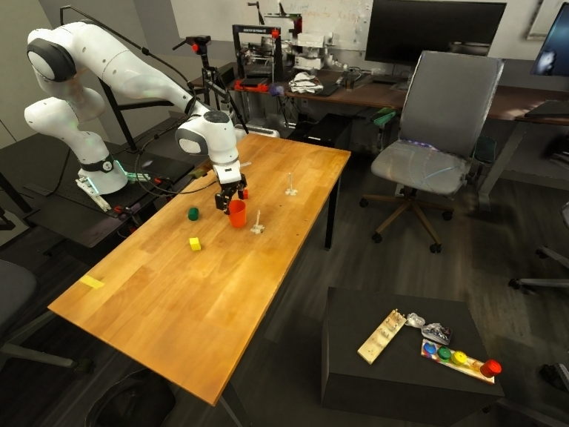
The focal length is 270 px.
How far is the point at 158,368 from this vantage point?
67.7 cm

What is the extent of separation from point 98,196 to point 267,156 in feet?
2.553

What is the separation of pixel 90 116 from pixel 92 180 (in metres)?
0.261

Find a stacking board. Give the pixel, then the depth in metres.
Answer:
[470, 366], 0.865 metres

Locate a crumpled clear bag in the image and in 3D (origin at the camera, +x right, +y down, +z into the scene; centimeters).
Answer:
(433, 329), at (50.5, 39.4, 92.8)

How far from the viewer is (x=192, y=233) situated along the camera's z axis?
101.4 cm

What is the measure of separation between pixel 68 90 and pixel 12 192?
1.787 ft

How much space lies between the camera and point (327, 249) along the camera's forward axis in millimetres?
1820

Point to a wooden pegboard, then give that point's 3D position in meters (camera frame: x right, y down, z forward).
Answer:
(378, 339), at (0.321, 0.432, 0.935)

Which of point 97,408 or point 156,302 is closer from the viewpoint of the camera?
point 156,302

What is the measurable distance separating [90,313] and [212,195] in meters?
0.591

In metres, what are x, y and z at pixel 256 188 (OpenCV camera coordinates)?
(-0.122, -0.109, 1.204)

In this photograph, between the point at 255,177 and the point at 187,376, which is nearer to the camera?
the point at 187,376

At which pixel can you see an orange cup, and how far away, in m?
[237, 204], 1.030 m

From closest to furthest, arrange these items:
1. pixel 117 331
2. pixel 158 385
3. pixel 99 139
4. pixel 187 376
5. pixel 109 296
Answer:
pixel 187 376 < pixel 117 331 < pixel 109 296 < pixel 99 139 < pixel 158 385

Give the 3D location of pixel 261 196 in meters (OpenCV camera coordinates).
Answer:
(-0.099, -0.071, 1.161)

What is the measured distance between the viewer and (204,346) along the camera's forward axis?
2.338ft

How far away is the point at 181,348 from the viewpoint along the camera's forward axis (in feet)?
2.331

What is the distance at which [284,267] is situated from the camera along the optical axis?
88.7cm

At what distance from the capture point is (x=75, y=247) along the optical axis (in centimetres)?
180.8

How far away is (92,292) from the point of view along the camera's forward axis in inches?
33.22
